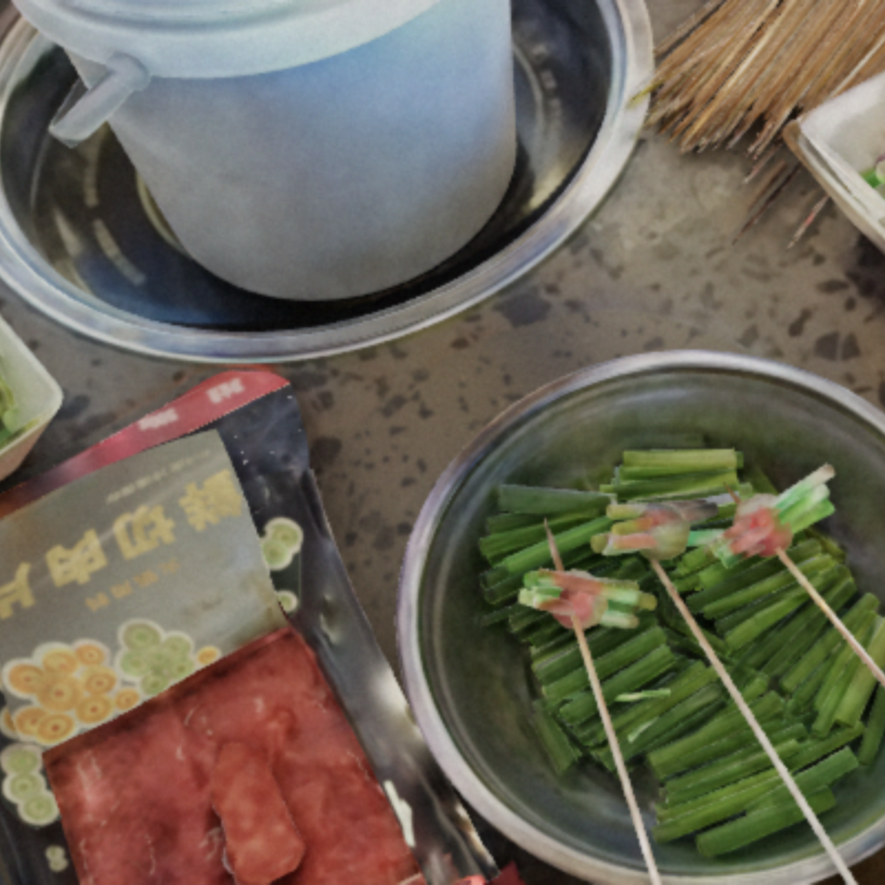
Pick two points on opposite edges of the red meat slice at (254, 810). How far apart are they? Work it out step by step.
Actual span ≈ 2.5 cm
Endpoints: (221, 825), (282, 798)
Span in pixels = sqrt((282 - 221)^2 + (825 - 798)^2) = 67 px
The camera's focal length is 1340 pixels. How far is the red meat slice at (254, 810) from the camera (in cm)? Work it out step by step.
Distance from the camera = focal length * actual span / span in pixels = 1340 * 2.5 / 67 = 50.0 cm
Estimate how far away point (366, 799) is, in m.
0.499
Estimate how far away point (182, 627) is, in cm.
51.9
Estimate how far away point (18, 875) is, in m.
0.495
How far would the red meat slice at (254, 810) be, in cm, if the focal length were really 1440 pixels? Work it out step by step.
Distance from the camera = focal length * actual span / span in pixels = 1440 * 2.5 / 67 = 53.7 cm
